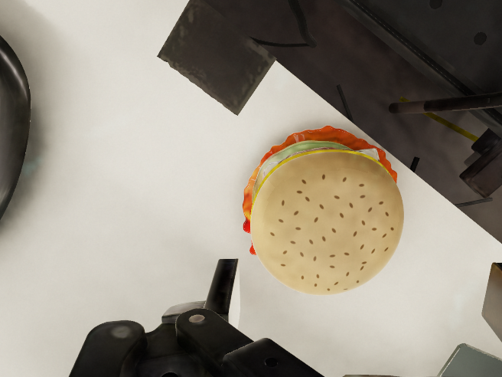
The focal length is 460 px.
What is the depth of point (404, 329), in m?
0.27
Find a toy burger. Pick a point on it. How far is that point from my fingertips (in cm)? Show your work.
Where the fingertips would meet: pixel (354, 270), depth: about 17.2 cm
Toy burger: pixel (314, 215), depth: about 18.8 cm
Forward = object depth - fingertip depth = 18.8 - 17.2 = 1.6 cm
Right of the fingertips: about -1.3 cm
Down from the fingertips: about -2.2 cm
Total distance = sqrt(forward^2 + right^2 + down^2) = sqrt(1.6^2 + (-1.3)^2 + (-2.2)^2) = 3.0 cm
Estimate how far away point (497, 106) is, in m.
0.21
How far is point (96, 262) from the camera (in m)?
0.27
